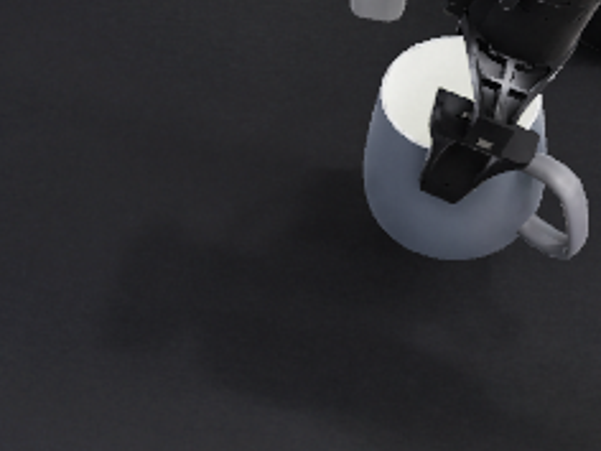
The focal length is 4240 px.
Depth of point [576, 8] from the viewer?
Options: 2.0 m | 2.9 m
2.0 m
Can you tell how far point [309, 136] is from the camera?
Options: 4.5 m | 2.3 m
2.3 m
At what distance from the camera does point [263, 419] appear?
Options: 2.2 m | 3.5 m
2.2 m
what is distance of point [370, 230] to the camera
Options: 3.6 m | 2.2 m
2.2 m
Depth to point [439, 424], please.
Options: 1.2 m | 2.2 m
2.2 m
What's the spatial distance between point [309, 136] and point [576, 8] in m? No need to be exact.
0.3 m.
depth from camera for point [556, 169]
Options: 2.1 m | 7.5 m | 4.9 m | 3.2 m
2.1 m
